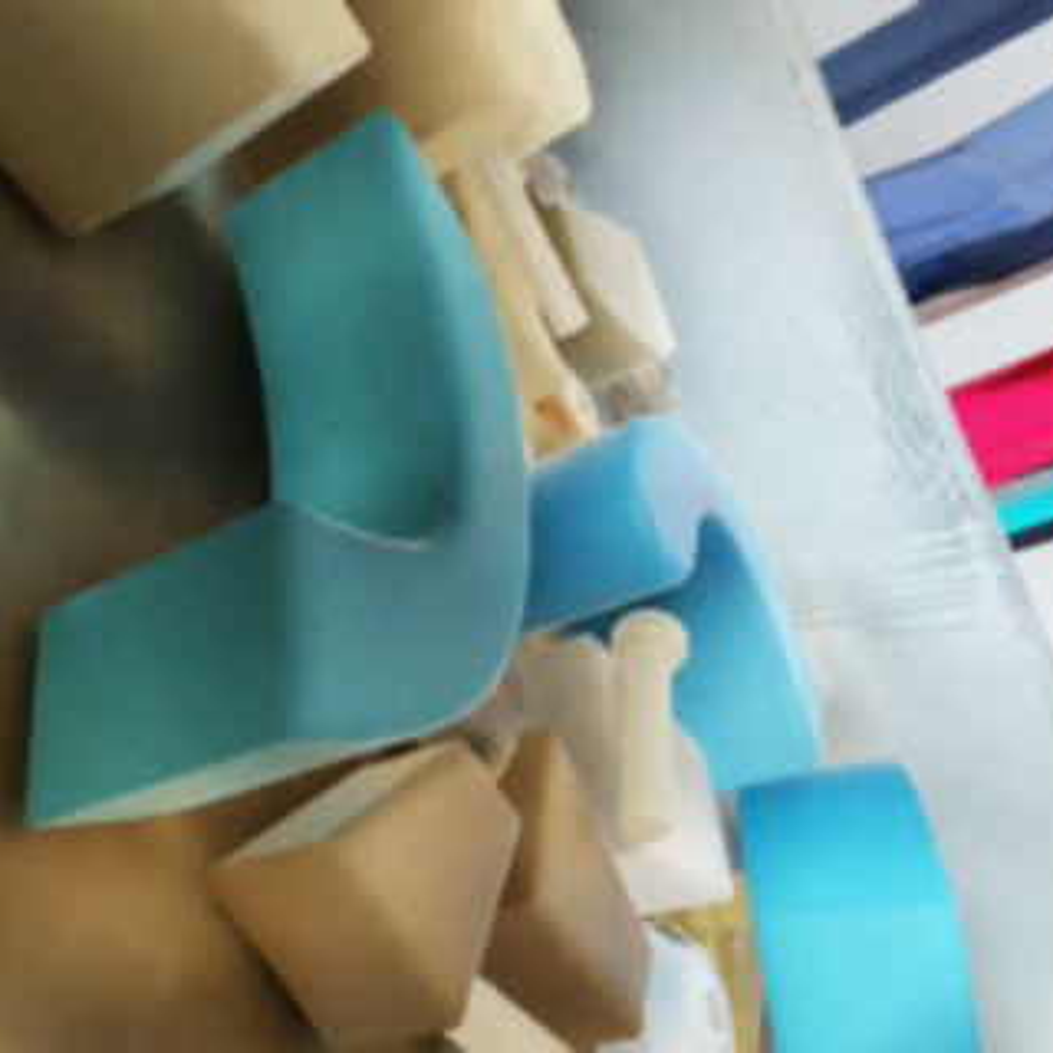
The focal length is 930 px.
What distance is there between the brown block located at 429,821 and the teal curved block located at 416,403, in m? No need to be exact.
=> 0.02 meters
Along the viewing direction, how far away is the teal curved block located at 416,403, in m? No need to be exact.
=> 0.05 meters
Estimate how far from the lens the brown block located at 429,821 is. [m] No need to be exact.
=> 0.04 meters
